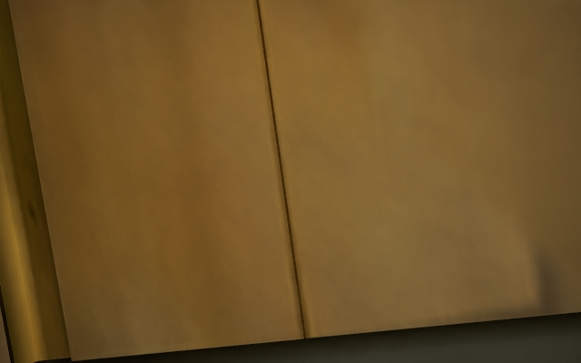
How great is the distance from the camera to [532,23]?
94.5 centimetres

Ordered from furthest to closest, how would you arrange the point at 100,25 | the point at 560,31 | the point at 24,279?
the point at 24,279, the point at 100,25, the point at 560,31

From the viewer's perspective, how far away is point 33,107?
3.414ft

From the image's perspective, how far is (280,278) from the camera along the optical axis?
3.366ft

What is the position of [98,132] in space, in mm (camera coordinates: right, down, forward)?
(-284, -72, 1033)

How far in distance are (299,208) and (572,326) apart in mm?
433

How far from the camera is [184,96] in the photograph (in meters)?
1.012

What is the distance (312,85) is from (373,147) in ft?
0.403

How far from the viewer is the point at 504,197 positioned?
0.976 metres

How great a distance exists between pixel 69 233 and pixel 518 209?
66.0 cm

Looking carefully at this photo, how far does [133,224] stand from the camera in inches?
41.06

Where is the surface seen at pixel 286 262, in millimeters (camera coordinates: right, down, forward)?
(-6, 119, 1022)

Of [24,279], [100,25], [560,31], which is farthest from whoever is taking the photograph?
[24,279]

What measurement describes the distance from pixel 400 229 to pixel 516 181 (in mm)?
173

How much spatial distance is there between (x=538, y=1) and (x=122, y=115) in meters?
0.607

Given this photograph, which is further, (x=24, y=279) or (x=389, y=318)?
(x=24, y=279)

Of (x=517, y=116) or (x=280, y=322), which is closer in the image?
(x=517, y=116)

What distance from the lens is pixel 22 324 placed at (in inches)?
43.04

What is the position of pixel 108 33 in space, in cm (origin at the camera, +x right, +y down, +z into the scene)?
(-26.5, -21.6, 101.4)

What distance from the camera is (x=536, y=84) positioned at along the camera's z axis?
953 millimetres

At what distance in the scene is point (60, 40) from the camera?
1.024m

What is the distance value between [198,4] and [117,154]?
24.9 cm

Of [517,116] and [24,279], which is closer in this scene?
[517,116]
